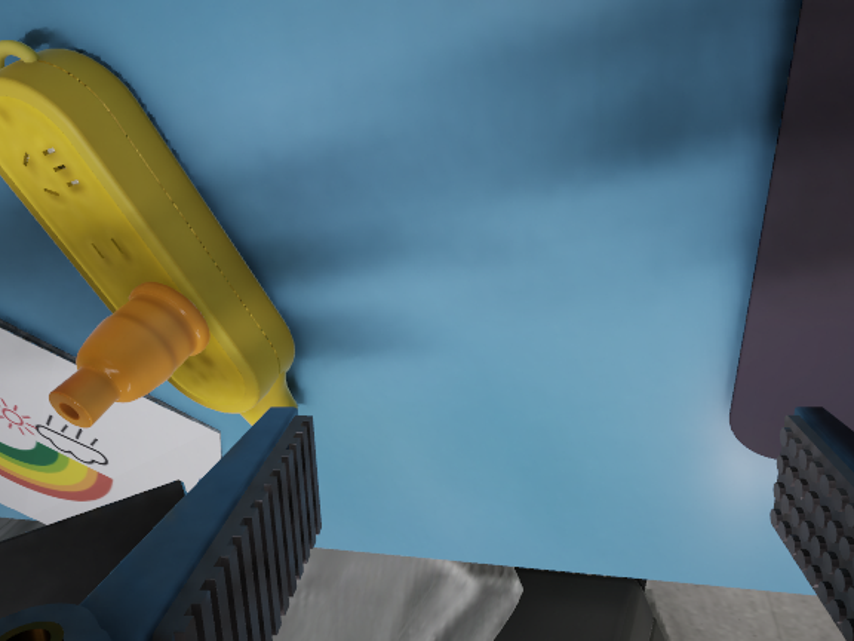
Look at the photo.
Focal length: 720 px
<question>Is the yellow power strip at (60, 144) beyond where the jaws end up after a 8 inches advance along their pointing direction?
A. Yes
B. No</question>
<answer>B.</answer>
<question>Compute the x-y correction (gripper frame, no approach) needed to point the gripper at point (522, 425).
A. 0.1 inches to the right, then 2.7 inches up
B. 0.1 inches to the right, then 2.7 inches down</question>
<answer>B.</answer>
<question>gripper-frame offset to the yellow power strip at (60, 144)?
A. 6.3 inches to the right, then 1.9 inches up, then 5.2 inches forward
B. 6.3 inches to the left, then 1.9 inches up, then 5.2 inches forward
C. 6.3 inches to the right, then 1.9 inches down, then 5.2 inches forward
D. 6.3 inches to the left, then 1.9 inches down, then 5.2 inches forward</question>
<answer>B.</answer>
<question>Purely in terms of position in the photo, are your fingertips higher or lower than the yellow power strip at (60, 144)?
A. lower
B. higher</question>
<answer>A.</answer>
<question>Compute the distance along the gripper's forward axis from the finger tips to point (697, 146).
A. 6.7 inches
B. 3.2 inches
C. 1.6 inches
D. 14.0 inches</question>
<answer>B.</answer>
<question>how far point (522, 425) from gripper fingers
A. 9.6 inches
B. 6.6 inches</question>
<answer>B.</answer>
